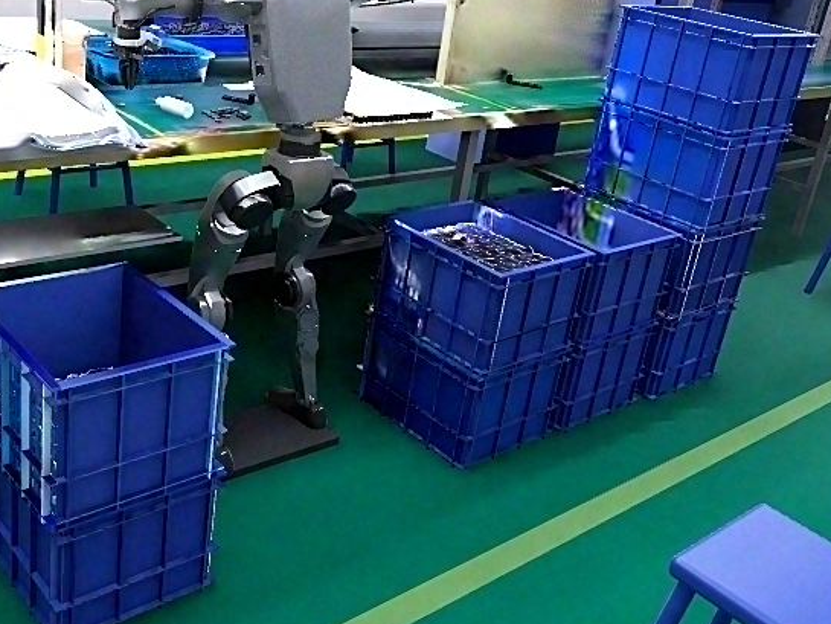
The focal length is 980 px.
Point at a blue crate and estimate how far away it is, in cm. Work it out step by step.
Pixel: (520, 304)
Endpoints: (383, 245), (571, 330)
Span in the image = √((571 − 383)² + (330 − 245)²) = 206 px
Physical span ≈ 51.8 cm
Distance = focal length × physical span ÷ span in the image = 980 × 51.8 ÷ 206 = 246.4 cm
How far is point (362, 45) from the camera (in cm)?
327.8
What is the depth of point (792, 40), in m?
2.58
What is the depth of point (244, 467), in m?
2.23
